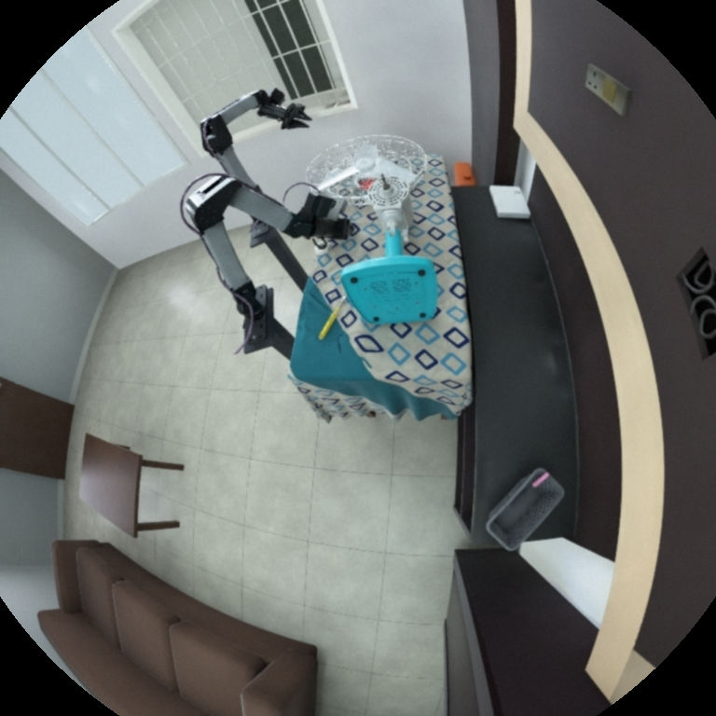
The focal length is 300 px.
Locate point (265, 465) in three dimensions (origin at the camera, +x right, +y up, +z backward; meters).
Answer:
(-0.512, -0.595, -1.510)

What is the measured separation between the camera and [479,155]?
116.4cm

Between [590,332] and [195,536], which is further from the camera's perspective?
[195,536]

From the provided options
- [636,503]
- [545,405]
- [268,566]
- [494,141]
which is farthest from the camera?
[268,566]

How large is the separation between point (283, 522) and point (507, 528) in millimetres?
1179

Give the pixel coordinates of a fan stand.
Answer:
[378,282]

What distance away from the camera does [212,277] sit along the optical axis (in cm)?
217.2

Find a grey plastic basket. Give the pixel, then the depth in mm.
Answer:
(507, 517), 606 mm

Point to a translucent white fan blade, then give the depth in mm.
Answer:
[362, 159], 933 mm

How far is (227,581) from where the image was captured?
4.251 feet

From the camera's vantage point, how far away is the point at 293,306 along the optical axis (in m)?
1.840

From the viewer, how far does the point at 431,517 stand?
48.30 inches

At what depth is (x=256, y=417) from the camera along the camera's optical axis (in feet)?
5.334

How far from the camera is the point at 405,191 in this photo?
717mm

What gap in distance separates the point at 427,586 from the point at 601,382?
1210mm

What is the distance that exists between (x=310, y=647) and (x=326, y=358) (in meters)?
1.563

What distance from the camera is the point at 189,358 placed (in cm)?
192.3

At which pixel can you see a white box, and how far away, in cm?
(512, 198), 91.0 cm

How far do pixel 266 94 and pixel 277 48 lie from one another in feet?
2.747

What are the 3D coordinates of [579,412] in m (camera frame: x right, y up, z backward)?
(0.591, -0.146, -0.629)

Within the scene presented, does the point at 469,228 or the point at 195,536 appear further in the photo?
the point at 195,536
